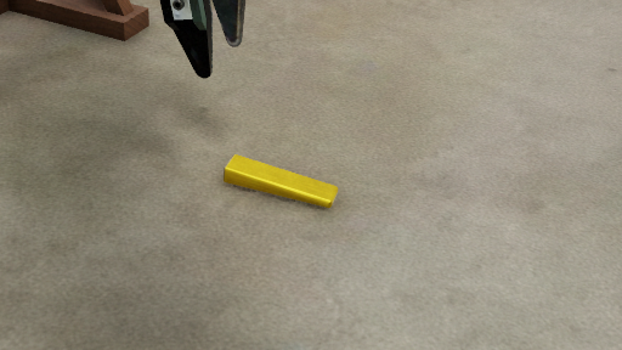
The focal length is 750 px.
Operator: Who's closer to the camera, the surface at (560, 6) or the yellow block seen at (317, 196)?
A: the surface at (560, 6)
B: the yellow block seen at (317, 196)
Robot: B
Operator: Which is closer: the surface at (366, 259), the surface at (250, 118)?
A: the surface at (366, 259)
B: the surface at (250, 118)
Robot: A
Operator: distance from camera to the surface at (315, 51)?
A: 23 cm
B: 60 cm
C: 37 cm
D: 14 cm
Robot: B
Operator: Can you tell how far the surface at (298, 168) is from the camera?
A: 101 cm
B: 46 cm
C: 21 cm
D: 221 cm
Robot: B
